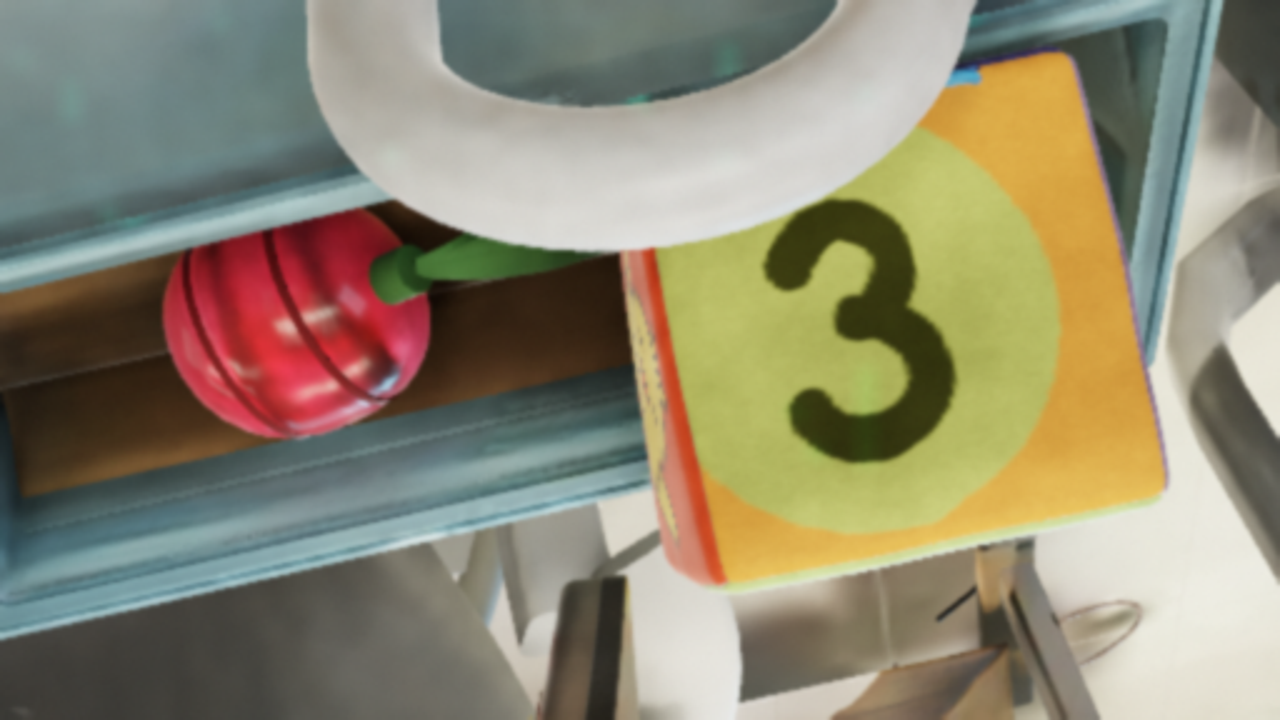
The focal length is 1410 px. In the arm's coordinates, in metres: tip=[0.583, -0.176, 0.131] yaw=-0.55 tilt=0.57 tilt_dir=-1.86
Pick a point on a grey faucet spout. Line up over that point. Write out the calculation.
Grey faucet spout: pixel (858, 118)
Spot straight below the gripper: (790, 142)
Error right in the picture ~ 0.002 m
Error up in the picture ~ 0.026 m
Picture right, in the arm's axes = (cos(yaw), sin(yaw)) = (cos(-0.55), sin(-0.55)) = (0.853, -0.523)
Picture up, in the arm's axes = (-sin(yaw), cos(yaw)) = (0.523, 0.853)
Move = error right * picture right + error up * picture up = 0.002 * (0.853, -0.523) + 0.026 * (0.523, 0.853) = (0.015, 0.021) m
Target = tip + move = (0.583, -0.176) + (0.015, 0.021) = (0.598, -0.155) m
Distance to move = sqrt(0.015**2 + 0.021**2) = 0.026 m
Already lined up (within 0.02 m)? 0.026 >= 0.02, so no
